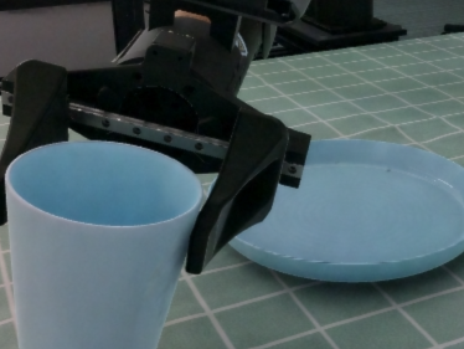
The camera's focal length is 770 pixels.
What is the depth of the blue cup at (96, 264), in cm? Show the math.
Physical size ≈ 6.4 cm
Endpoints: (11, 264), (183, 264)
Apparent size = 183 − 11 = 172 px
Distance = focal length × physical size / apparent size = 770 × 6.4 / 172 = 28.7 cm
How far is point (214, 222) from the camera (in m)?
0.301
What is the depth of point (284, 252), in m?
0.463
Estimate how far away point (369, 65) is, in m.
0.841
